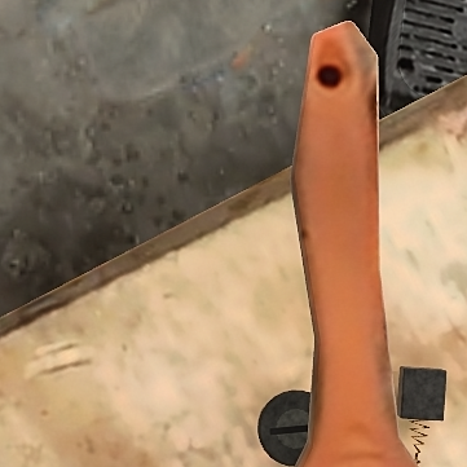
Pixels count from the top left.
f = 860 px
width of the grey carbon brush at (427, 402)? Answer: I'd say 15 mm.
Let me know the depth of the grey carbon brush at (427, 402). Answer: It's about 270 mm away.
